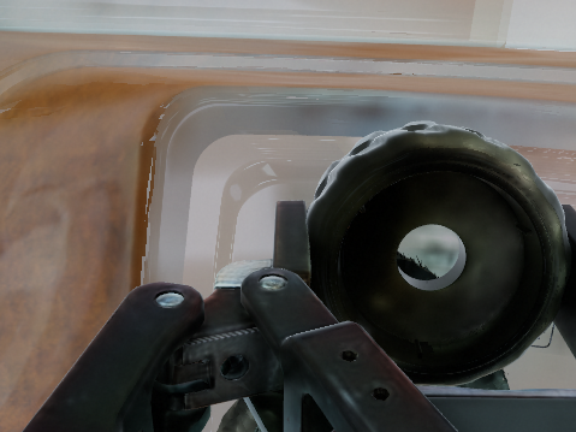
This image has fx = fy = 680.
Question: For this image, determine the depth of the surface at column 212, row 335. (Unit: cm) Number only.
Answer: 11.8

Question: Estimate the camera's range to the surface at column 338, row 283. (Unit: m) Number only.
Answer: 0.145

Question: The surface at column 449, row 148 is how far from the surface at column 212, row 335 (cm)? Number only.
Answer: 6.1

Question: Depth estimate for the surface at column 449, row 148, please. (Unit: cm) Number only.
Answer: 13.8

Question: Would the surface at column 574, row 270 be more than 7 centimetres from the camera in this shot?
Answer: yes

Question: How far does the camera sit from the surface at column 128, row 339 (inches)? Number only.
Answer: 4.2

